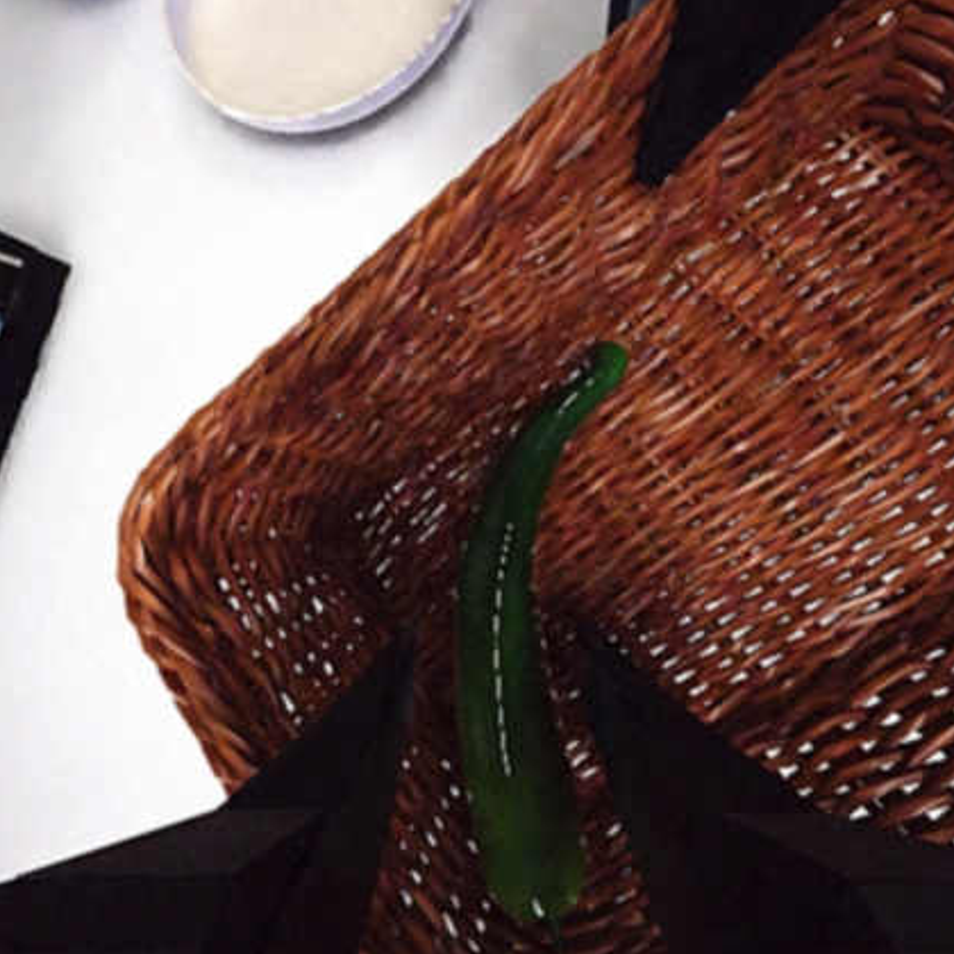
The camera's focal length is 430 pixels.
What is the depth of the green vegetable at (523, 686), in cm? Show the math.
Real span ≈ 13.1 cm
Edges: (505, 913), (547, 395)
Span in the image = √((547 − 505)² + (913 − 395)²) = 520 px
Depth = focal length × real span / span in the image = 430 × 13.1 / 520 = 10.8 cm
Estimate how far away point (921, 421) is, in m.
0.119
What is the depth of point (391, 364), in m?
0.122
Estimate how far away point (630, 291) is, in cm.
14.0
